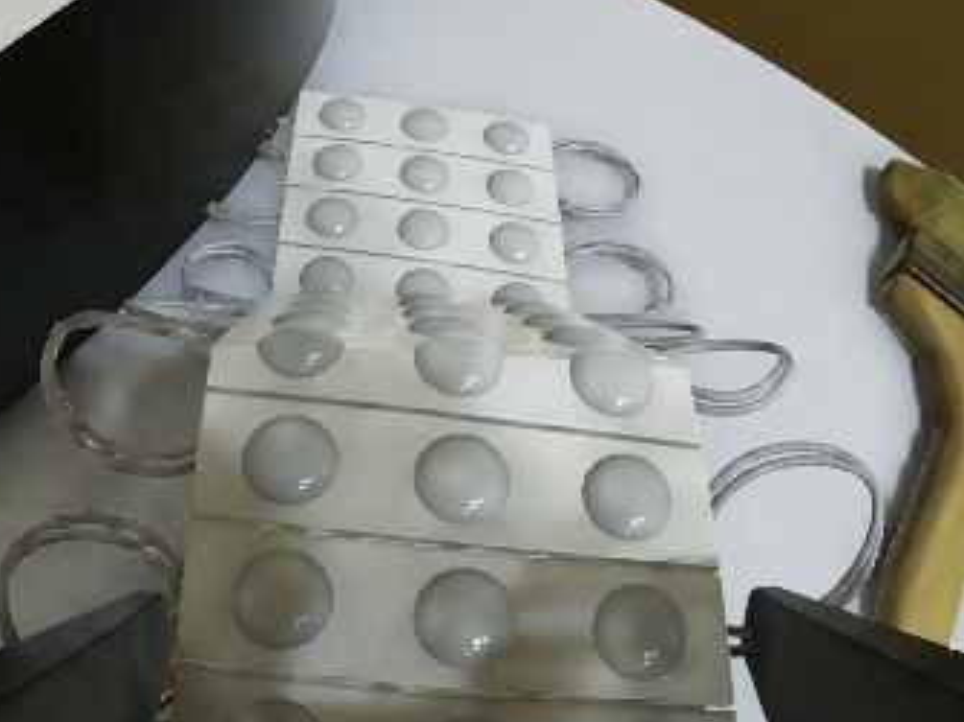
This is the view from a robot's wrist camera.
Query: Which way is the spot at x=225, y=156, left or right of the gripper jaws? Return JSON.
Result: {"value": "left"}
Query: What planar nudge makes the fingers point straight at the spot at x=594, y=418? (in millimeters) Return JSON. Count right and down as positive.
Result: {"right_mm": 21, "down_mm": -27}
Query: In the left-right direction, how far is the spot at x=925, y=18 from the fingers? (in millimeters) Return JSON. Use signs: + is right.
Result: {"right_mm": 248}
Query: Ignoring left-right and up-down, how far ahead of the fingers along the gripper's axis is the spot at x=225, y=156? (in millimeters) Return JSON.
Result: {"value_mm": 112}
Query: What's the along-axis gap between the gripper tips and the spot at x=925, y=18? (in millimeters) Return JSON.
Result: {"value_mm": 242}
